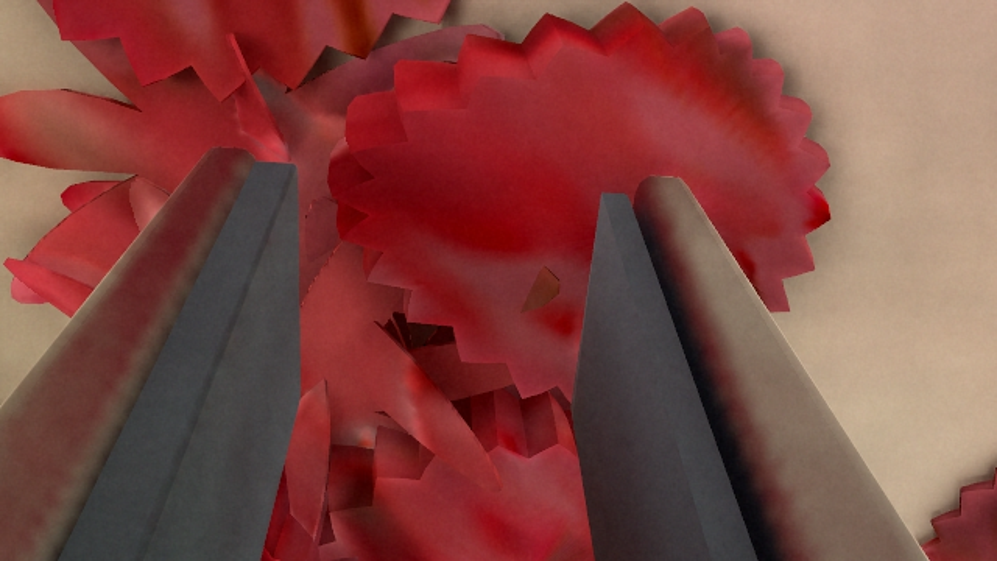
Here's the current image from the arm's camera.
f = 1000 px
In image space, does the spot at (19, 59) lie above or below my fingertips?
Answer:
above
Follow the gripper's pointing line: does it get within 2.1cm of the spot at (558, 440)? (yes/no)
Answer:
no
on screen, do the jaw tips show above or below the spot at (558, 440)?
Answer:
above
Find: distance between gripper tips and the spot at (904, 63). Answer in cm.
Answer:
5.2
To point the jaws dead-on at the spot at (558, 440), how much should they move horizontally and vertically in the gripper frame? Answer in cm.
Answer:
right 1.2, down 3.2
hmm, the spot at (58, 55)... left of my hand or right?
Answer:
left
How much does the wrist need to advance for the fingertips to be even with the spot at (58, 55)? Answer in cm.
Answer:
2.5
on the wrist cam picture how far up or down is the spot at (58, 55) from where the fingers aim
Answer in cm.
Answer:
up 1.3
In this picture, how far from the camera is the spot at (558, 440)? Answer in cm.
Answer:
11.5
